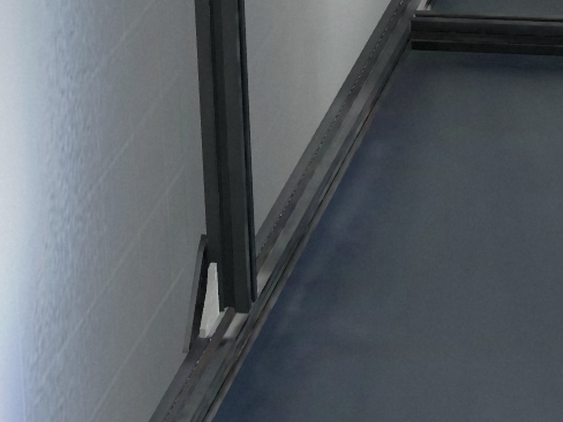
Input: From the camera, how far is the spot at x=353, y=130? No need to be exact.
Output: around 6 ft
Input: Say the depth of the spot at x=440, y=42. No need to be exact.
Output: around 6 ft
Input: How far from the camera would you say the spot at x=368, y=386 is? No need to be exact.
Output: around 5 ft
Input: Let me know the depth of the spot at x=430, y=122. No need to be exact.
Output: around 6 ft
